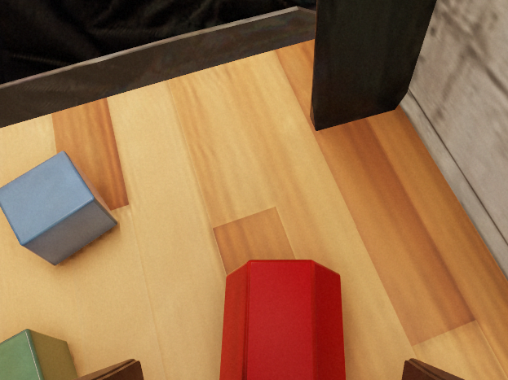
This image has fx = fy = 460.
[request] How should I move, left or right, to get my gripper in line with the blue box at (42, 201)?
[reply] left
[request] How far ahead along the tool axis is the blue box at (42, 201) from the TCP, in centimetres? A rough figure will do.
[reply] 7 centimetres
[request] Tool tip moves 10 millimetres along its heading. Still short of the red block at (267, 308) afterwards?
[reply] yes
